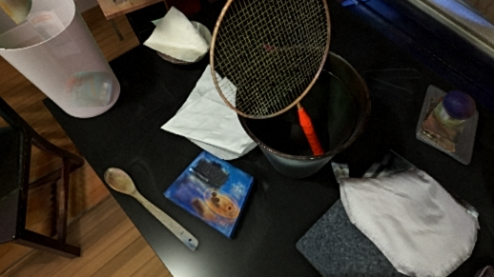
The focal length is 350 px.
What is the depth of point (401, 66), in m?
1.135
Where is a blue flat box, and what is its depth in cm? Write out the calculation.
Pixel: (230, 190)
Edge pixels: (184, 171), (243, 209)
Apparent size = sqrt((243 - 184)**2 + (209 - 171)**2) = 70 px
Actual size ~ 18.0 cm
Depth = focal length * actual size / apparent size = 350 * 18.0 / 70 = 90.0 cm
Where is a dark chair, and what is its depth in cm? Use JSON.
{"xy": [10, 208], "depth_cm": 113.7}
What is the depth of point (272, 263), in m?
0.817
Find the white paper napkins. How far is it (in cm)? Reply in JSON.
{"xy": [186, 45], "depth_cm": 107.3}
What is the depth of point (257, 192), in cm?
89.9
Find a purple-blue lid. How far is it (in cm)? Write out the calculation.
Pixel: (461, 105)
Edge pixels: (447, 93), (470, 117)
Apparent size = sqrt((470 - 447)**2 + (117 - 93)**2) = 33 px
Actual size ~ 8.3 cm
Depth = focal length * actual size / apparent size = 350 * 8.3 / 33 = 88.0 cm
